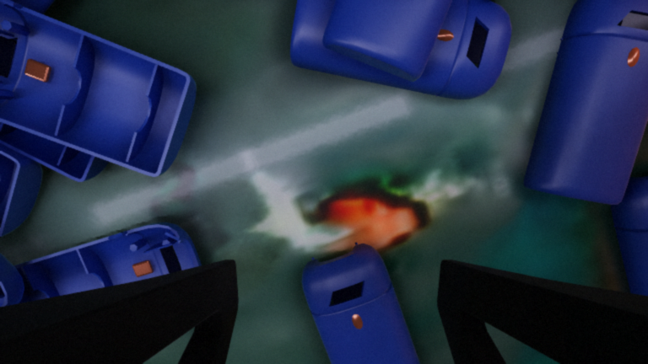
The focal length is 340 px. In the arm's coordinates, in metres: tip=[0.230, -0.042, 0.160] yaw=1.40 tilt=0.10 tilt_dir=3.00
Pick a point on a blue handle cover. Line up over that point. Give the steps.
Blue handle cover: at (66, 64)
Going straight down, the gripper lands at: (332, 214)
Offset right in the image ≈ -0.108 m
Offset up in the image ≈ 0.068 m
Image right, in the arm's axes = (cos(yaw), sin(yaw)) = (cos(1.40), sin(1.40)) = (0.170, 0.985)
Image up, in the arm's axes = (-sin(yaw), cos(yaw)) = (-0.985, 0.170)
Move = offset right × image right + offset up × image up = -0.108 × (0.170, 0.985) + 0.068 × (-0.985, 0.170) = (-0.085, -0.095) m
New position = tip + move = (0.230, -0.042) + (-0.085, -0.095) = (0.145, -0.137) m
Distance to move = √((-0.085)² + (-0.095)²) = 0.127 m
Lined up before moving (within 0.02 m)? 0.127 ≥ 0.02, so no
